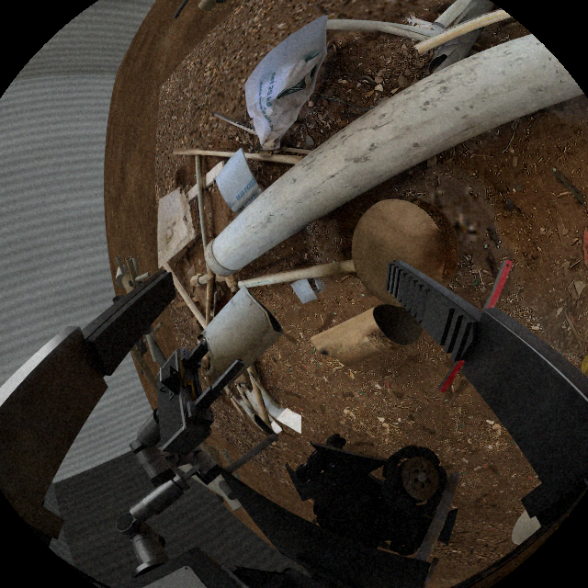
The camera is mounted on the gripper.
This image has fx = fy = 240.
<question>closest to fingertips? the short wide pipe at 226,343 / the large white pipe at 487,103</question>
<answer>the short wide pipe</answer>
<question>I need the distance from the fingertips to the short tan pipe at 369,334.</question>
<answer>344 millimetres</answer>
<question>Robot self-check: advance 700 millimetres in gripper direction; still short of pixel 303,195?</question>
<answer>no</answer>
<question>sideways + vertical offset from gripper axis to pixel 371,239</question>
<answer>right 147 millimetres / down 33 millimetres</answer>
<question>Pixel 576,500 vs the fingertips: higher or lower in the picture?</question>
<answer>lower</answer>
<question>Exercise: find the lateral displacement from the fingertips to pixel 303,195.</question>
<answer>right 40 millimetres</answer>
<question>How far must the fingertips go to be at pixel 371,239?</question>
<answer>319 millimetres</answer>
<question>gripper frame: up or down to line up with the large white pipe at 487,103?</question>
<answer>up</answer>
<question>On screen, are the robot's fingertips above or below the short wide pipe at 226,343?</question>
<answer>above</answer>
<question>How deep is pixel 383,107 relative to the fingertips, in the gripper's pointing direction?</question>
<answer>250 millimetres</answer>
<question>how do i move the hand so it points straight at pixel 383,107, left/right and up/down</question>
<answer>right 150 millimetres / up 180 millimetres</answer>
